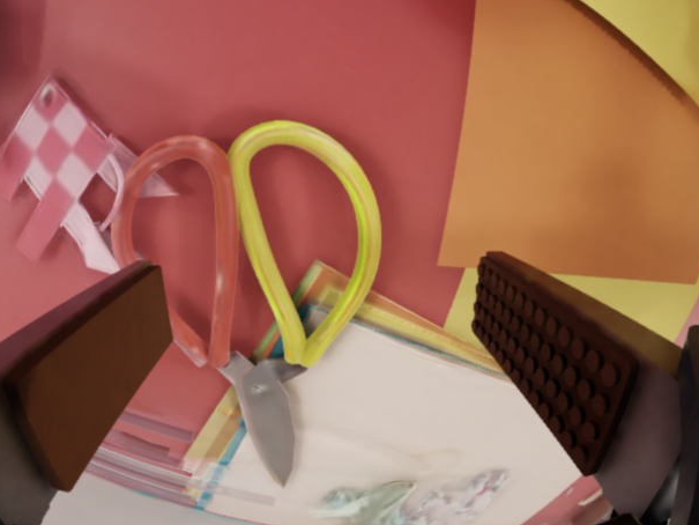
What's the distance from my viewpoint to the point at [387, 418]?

about 19.9 centimeters

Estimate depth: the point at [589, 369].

about 4.5 centimeters

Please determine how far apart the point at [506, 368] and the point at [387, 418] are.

about 14.3 centimeters

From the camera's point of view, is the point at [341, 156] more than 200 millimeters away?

no

